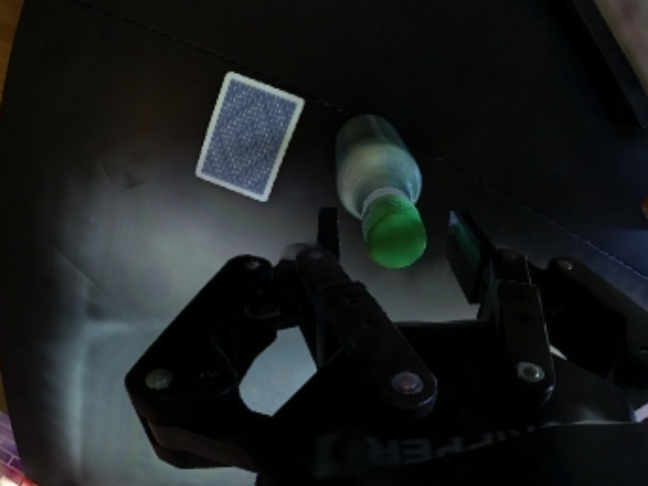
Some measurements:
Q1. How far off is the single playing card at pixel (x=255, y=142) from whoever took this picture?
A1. About 312mm

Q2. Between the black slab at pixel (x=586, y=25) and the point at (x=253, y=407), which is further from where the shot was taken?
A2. The point at (x=253, y=407)

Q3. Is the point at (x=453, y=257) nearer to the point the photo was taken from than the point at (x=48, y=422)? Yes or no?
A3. Yes

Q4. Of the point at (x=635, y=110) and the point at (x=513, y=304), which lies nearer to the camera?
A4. The point at (x=513, y=304)

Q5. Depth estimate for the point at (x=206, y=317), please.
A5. About 97mm

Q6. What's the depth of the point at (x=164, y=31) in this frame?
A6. About 274mm

